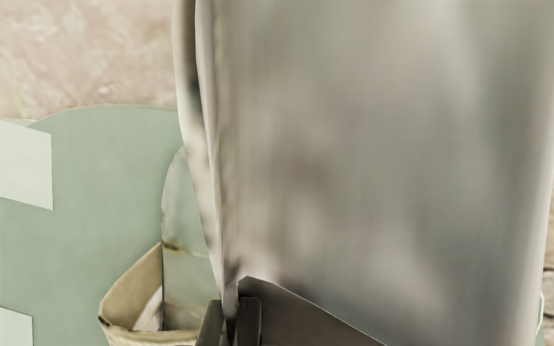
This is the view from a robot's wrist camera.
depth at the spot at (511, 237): 11.9 cm
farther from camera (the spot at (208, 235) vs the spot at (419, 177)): the spot at (208, 235)
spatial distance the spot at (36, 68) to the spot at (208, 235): 25.6 cm
